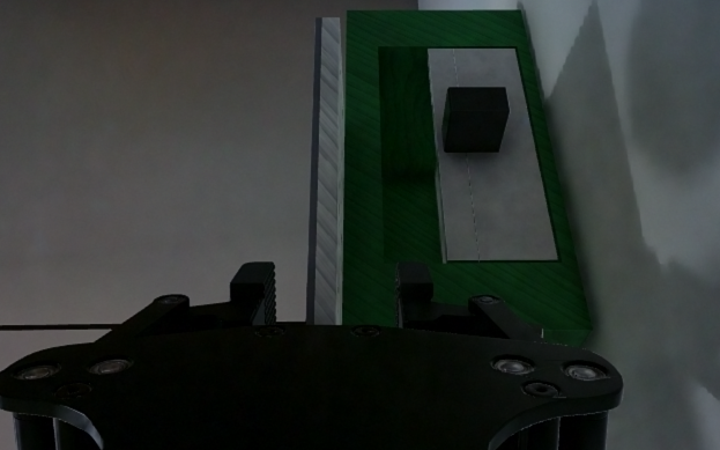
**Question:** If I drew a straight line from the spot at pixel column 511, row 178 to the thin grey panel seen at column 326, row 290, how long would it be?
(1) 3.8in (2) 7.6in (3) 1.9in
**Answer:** 1

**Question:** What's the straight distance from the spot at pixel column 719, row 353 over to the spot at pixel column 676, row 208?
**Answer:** 1.3in

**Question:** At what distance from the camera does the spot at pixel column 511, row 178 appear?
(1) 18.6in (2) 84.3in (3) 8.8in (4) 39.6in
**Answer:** 3

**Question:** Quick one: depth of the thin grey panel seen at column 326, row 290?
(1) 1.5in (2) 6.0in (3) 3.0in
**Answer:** 2

